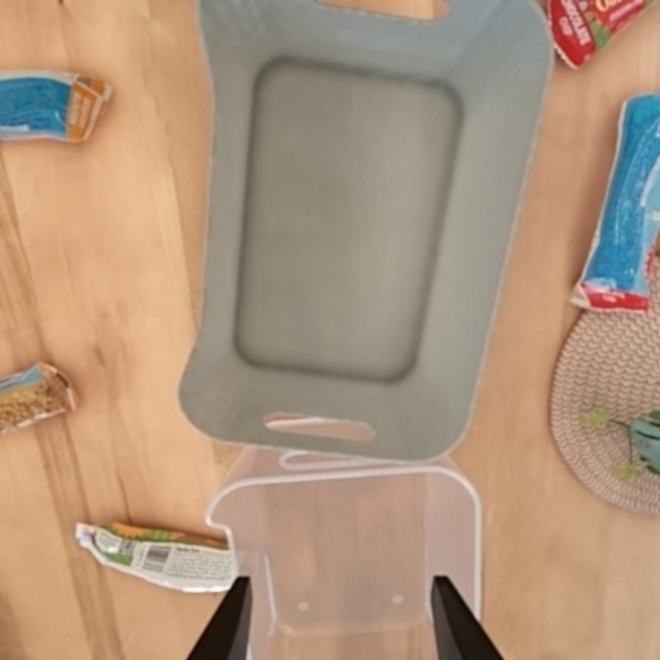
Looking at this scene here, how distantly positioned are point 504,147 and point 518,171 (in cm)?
2.1

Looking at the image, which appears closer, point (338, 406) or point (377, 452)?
point (377, 452)

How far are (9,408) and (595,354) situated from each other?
1.197 ft

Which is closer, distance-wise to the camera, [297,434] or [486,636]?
[486,636]

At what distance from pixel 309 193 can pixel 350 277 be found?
55 mm

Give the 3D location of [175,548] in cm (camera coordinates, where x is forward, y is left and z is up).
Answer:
(30.0, 10.6, -15.1)

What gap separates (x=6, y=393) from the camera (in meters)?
0.263

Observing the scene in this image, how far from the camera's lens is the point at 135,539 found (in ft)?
0.968

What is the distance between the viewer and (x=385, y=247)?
0.261 meters

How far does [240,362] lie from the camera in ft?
0.887

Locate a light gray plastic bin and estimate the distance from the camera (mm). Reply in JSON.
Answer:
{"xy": [345, 265], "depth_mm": 264}

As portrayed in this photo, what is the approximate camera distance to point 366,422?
0.764 ft

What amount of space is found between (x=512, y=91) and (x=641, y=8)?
0.098 m

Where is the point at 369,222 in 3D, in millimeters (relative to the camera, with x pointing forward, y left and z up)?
(258, -23, 64)

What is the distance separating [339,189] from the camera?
253mm

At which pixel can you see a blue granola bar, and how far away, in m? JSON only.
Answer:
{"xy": [637, 180], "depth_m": 0.235}

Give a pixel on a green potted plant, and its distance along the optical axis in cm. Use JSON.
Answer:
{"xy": [646, 428], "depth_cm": 23.8}

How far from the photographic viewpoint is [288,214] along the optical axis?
256 millimetres

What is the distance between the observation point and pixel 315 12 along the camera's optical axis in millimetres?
189

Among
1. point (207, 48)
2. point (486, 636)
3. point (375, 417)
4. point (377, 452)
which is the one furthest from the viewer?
point (375, 417)
